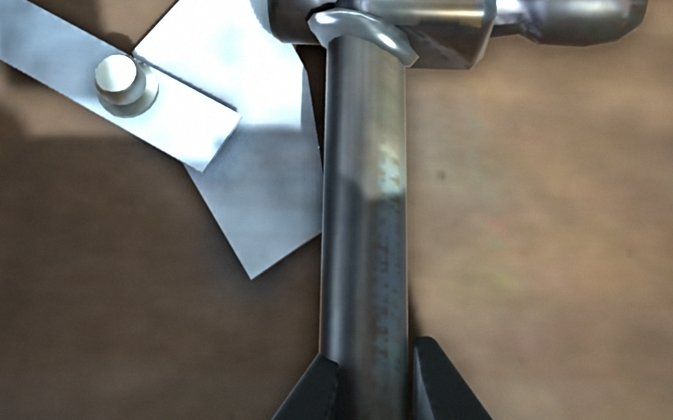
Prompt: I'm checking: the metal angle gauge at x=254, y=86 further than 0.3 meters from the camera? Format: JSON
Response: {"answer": false}

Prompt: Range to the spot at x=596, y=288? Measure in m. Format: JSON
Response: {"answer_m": 0.123}

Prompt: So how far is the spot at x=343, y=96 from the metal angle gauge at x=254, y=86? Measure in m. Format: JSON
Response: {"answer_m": 0.027}

